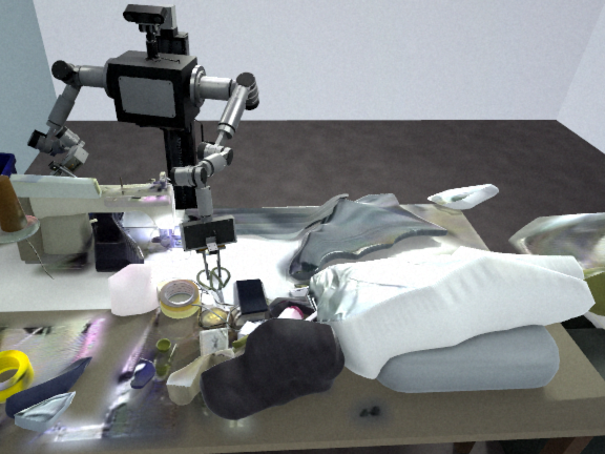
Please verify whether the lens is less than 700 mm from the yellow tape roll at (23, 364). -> no
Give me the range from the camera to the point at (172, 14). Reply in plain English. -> It's roughly 1774 mm from the lens.
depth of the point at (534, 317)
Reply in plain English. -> It's roughly 1138 mm from the lens.
